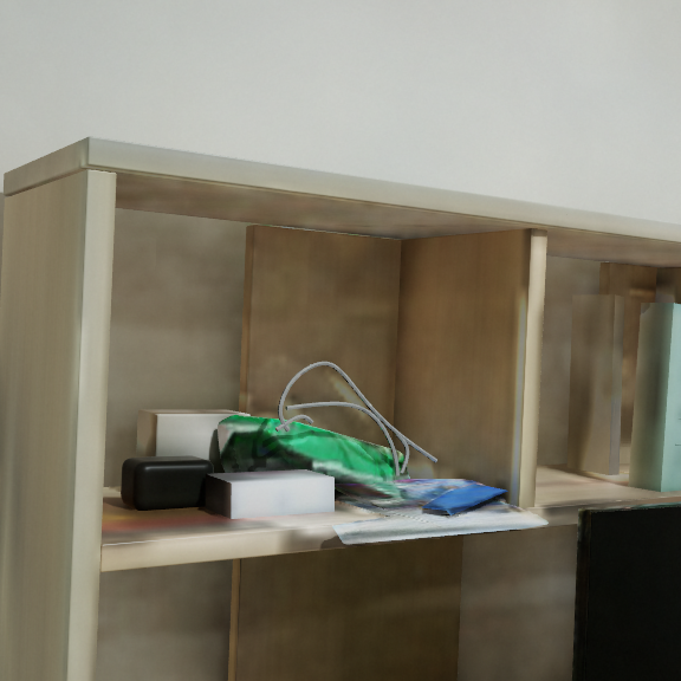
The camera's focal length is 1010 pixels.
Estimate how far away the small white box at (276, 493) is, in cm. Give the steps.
True span: about 10.5 cm
Edges: (205, 496), (334, 491)
Apparent span = sqrt((334 - 205)^2 + (496 - 491)^2) = 129 px
Distance = focal length * true span / apparent span = 1010 * 10.5 / 129 = 82.2 cm
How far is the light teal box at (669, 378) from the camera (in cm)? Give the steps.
True span: about 19.5 cm
Edges: (664, 491), (673, 302)
Apparent span = sqrt((673 - 664)^2 + (491 - 302)^2) = 189 px
Distance = focal length * true span / apparent span = 1010 * 19.5 / 189 = 104.2 cm
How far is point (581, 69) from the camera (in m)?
1.250
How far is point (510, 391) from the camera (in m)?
0.915
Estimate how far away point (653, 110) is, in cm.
132.7
